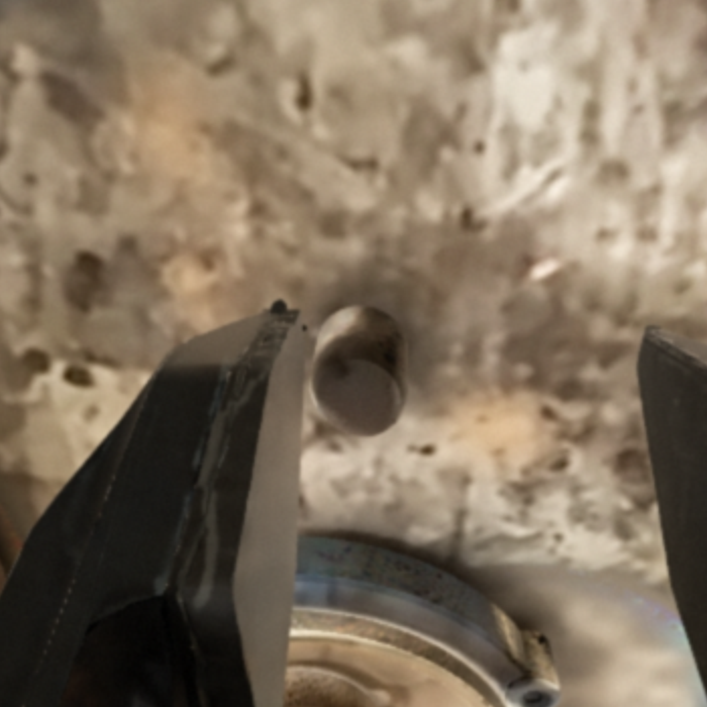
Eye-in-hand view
Input: Give me the depth of point 322,499. Answer in millimeters.
Output: 165 millimetres
Input: How far does the camera sit from point 378,324 (millimeters)?
Output: 137 millimetres
Input: Along the viewing direction, how far away is point 508,665 (millimeters)?
Output: 163 millimetres
